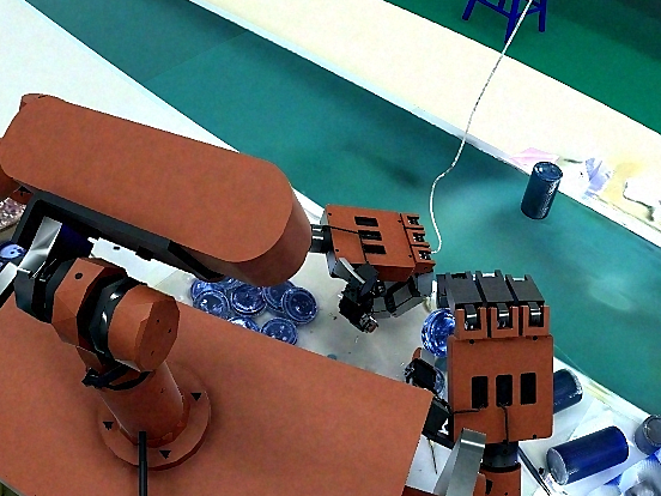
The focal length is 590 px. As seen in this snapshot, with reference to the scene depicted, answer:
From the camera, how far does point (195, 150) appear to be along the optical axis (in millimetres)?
233

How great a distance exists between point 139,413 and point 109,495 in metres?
0.06

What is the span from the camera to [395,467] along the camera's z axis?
12.24 inches

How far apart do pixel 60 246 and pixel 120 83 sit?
4.545 feet

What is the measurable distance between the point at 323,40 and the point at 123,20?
66.6cm

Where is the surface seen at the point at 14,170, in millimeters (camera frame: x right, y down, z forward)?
(-148, -33, 246)

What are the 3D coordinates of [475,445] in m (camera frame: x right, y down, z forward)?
(0.085, 0.121, 0.336)

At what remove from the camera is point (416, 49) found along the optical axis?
1.61m

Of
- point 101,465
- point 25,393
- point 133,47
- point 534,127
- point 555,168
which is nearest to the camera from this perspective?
point 101,465

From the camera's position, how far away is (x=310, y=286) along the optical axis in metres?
1.06

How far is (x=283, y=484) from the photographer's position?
0.30 meters

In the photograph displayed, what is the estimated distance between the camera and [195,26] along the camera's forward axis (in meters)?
1.68

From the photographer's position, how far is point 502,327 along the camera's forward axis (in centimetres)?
62.8

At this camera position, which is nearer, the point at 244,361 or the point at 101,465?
the point at 101,465

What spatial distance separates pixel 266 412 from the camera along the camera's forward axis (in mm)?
333

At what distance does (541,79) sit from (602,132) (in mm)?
258

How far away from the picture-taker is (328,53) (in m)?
1.58

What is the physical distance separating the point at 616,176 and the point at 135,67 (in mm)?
1297

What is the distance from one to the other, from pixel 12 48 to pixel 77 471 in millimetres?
1747

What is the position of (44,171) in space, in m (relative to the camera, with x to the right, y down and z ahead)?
(-0.129, -0.032, 0.243)

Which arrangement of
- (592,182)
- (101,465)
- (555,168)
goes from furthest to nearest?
(592,182) → (555,168) → (101,465)

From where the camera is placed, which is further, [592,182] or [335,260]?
[592,182]

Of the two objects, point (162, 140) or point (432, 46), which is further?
point (432, 46)
